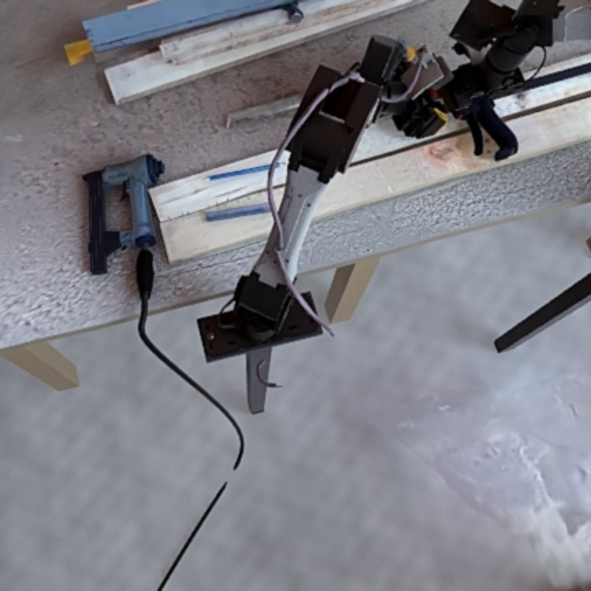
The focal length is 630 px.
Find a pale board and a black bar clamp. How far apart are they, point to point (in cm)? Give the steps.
Pale board: at (205, 37), depth: about 127.6 cm
Black bar clamp: at (479, 115), depth: about 118.5 cm
Difference across the image: about 55.1 cm
Depth difference = 127.6 - 118.5 = 9.1 cm
Total distance = sqrt(difference across the image^2 + depth difference^2) = sqrt(55.1^2 + 9.1^2) = 55.8 cm
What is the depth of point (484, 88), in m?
1.096
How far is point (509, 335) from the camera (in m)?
1.876
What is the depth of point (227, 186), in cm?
120.2
